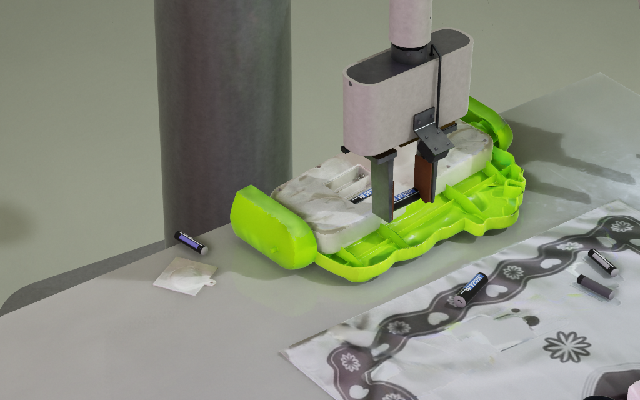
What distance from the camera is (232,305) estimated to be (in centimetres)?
245.6

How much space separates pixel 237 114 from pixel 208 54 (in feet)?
0.28

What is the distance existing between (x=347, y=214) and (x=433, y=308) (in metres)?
0.14

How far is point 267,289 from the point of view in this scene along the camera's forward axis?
248.1 centimetres

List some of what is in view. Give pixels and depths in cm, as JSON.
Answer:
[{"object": "aa battery", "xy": [474, 282], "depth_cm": 246.1}, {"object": "white battery cover", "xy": [188, 281], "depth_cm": 248.2}, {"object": "aaa battery", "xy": [197, 249], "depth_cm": 252.9}, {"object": "grey battery", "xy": [589, 282], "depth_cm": 246.9}]

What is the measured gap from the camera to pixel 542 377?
235.2cm

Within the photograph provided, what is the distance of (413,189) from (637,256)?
247 millimetres

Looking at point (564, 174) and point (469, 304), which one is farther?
point (564, 174)

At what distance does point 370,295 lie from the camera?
2.47 m

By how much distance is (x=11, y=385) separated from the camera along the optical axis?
7.697 feet

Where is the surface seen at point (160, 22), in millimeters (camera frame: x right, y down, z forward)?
(-181, -200, 2732)

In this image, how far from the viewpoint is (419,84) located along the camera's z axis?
238.3cm

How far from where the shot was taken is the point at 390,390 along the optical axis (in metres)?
2.34

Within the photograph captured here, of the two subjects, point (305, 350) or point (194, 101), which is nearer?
point (305, 350)

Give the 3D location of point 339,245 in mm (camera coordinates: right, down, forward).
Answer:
(20, 48, 2500)

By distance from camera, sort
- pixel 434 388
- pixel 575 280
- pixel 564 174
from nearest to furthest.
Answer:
pixel 434 388 < pixel 575 280 < pixel 564 174

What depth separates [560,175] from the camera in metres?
2.66

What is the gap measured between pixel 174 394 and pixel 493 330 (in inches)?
13.00
